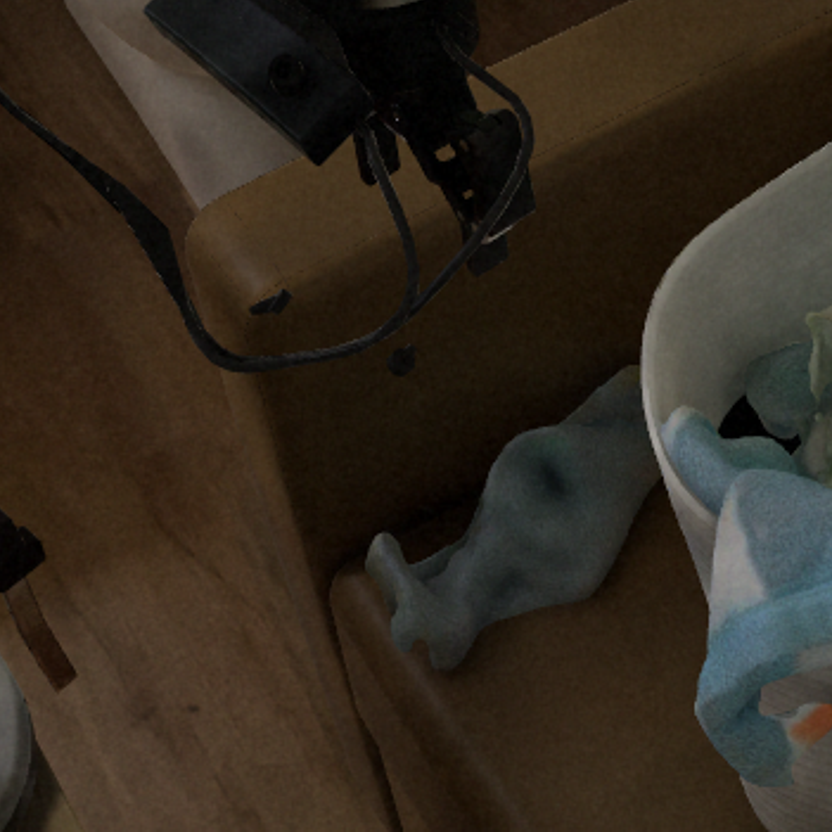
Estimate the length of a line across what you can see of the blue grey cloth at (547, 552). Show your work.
Real span: about 10.3 cm
Opposite edges: (493, 467), (579, 602)
Span in pixels = sqrt((579 - 493)^2 + (602 - 467)^2) = 160 px
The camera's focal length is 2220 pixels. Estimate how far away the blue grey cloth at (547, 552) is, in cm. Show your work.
Depth = focal length * real span / span in pixels = 2220 * 10.3 / 160 = 142.9 cm
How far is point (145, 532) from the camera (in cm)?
208.6
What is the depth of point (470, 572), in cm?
136.4
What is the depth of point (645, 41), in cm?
134.3
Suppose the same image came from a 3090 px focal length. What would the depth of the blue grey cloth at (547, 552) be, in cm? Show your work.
Depth = focal length * real span / span in pixels = 3090 * 10.3 / 160 = 198.9 cm
